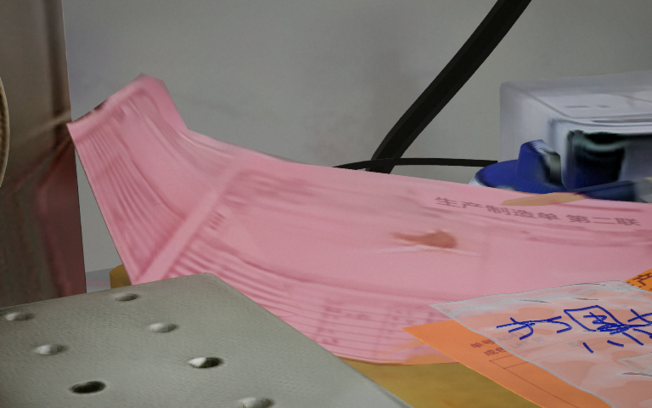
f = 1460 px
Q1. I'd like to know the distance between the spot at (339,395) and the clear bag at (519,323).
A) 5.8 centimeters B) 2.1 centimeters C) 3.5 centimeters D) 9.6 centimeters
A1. D)

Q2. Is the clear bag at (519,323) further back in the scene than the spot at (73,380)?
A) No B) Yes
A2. B)

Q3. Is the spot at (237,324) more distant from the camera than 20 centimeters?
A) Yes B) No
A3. A)

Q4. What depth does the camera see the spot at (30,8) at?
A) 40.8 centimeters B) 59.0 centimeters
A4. A)

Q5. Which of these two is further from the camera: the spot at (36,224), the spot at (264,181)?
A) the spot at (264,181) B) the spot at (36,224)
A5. A)

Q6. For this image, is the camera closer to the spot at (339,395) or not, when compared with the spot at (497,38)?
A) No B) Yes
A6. B)

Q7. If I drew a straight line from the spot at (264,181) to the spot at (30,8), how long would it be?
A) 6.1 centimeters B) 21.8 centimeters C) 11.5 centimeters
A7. C)

